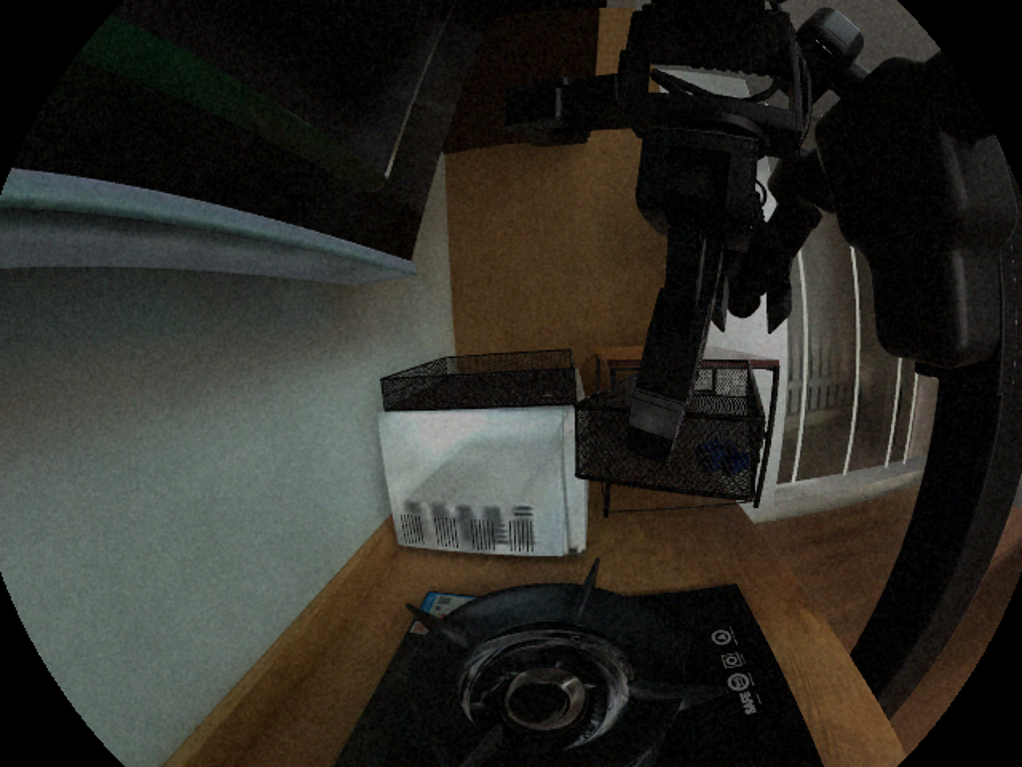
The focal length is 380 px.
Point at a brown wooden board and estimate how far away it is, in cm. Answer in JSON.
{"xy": [625, 360], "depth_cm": 55.2}
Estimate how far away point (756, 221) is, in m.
0.360
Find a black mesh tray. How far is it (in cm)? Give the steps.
Pixel: (479, 392)
Endpoints: (381, 386), (574, 376)
Size in the image = √((574 - 381)² + (386 - 376)²) = 193 px
Actual size ≈ 26.7 cm
Depth = focal length · actual size / size in the image = 380 · 26.7 / 193 = 52.6 cm
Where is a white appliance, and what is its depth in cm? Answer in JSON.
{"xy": [521, 484], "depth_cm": 48.1}
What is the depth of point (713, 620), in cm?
32.1
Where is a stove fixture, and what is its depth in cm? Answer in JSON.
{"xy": [655, 687], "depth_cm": 20.3}
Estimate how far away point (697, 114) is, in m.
0.135
